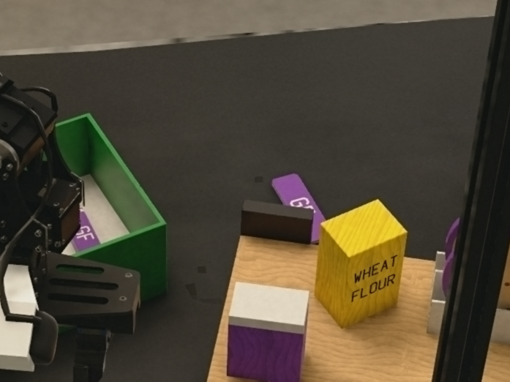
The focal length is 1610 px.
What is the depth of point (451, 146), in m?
1.517
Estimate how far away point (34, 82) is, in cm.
154.7
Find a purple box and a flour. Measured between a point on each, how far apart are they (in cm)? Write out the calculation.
Purple box: pixel (255, 328), depth ≈ 110.3 cm
Flour: pixel (344, 270), depth ≈ 114.1 cm
Offset in the image plane ≈ 7.1 cm
Depth offset = 114.1 - 110.3 = 3.8 cm
Distance = sqrt(offset in the image plane^2 + depth offset^2) = sqrt(7.1^2 + 3.8^2) = 8.1 cm
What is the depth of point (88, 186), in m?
1.430
